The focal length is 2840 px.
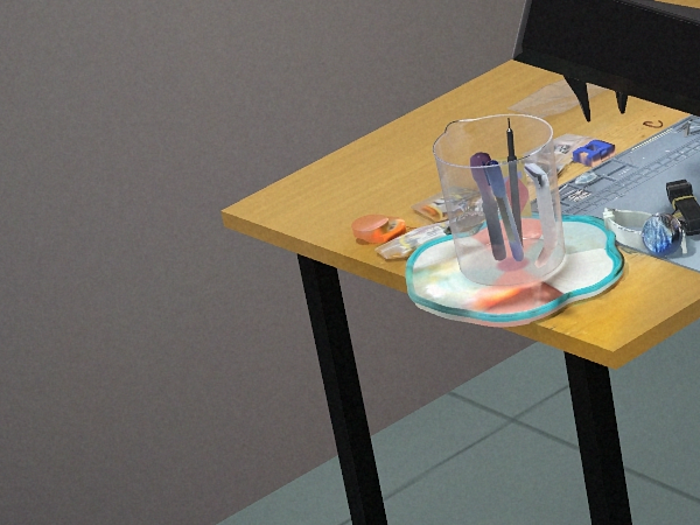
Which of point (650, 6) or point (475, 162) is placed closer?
point (650, 6)

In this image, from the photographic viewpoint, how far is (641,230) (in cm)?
293.3

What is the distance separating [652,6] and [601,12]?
4.4 centimetres

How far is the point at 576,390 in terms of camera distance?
2896 mm

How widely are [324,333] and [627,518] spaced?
46.6 cm

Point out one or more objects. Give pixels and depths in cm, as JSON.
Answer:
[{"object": "white strap watch", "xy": [662, 237], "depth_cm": 286.3}, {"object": "black strap watch", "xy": [690, 207], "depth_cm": 291.3}, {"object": "clear plastic measuring jug", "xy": [522, 195], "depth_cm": 281.0}, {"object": "orange disc", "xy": [384, 230], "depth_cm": 302.1}]

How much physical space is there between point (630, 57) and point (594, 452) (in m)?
0.613

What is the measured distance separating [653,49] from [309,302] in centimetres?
91.1

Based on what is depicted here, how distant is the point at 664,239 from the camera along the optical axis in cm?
286.2

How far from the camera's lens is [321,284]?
322.0 cm

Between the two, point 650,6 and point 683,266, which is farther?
point 683,266

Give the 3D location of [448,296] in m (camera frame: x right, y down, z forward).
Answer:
(0.100, 0.035, 2.863)

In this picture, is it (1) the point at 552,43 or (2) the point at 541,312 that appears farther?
(2) the point at 541,312

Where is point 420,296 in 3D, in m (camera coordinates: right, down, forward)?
(0.071, 0.035, 2.865)

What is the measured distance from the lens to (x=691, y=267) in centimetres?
284.0

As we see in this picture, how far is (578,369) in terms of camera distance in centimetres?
287.8

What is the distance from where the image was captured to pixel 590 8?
243.2cm

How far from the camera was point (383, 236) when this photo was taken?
3017mm
